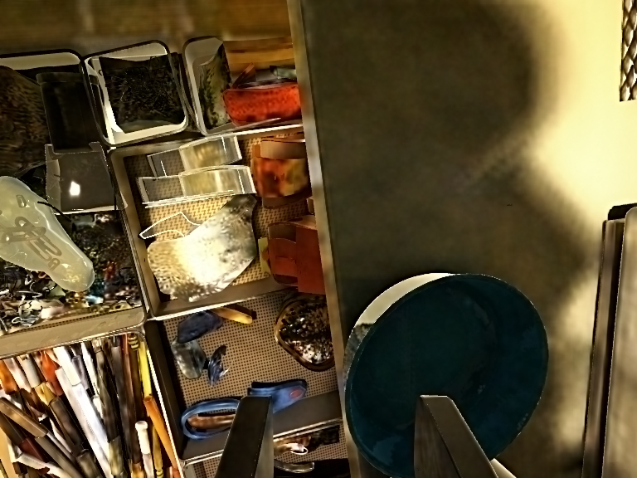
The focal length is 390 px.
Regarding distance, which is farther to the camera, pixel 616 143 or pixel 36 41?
pixel 36 41

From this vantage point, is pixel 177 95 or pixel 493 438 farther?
pixel 177 95

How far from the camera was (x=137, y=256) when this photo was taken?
33.9 centimetres

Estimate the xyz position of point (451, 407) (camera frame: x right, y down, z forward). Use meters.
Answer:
(0.027, 0.034, 0.078)

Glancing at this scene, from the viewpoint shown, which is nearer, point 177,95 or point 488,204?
point 488,204

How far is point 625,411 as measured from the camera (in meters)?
0.246

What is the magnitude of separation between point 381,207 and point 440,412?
0.150 m

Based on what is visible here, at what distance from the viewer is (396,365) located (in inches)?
9.23

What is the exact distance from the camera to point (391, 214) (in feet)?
0.720

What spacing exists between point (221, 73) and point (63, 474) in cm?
39.8

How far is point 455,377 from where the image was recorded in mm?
247

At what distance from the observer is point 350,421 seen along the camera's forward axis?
0.190 m

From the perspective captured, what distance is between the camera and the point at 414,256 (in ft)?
0.749

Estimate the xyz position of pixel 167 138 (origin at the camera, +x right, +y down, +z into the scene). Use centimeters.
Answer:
(-14.2, -9.5, 36.8)

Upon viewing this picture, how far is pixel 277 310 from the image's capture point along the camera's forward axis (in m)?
0.426

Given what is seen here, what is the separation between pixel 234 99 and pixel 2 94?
0.174m

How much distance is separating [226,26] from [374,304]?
24.2 centimetres
